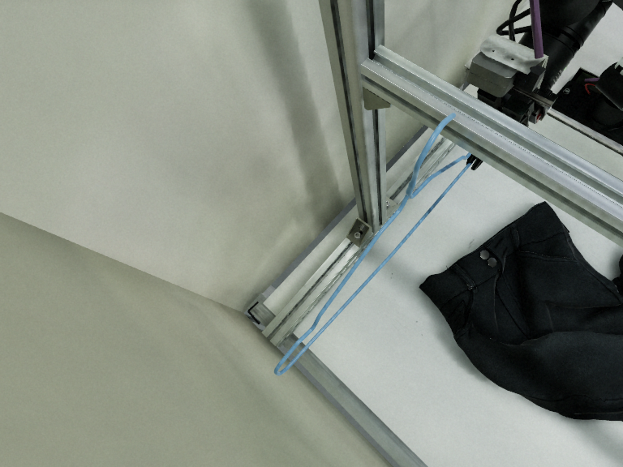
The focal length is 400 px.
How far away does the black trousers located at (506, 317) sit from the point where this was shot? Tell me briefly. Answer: It's 75.4 centimeters away.
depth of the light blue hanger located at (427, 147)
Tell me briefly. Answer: 28.3 centimeters, roughly.
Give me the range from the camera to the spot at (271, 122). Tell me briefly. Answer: Its depth is about 54.8 centimeters.
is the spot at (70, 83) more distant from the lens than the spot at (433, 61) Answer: no
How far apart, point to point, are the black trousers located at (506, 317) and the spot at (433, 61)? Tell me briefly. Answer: Straight line: 51.6 centimeters.
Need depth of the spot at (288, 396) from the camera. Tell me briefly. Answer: The spot at (288, 396) sits about 59.9 centimeters away.
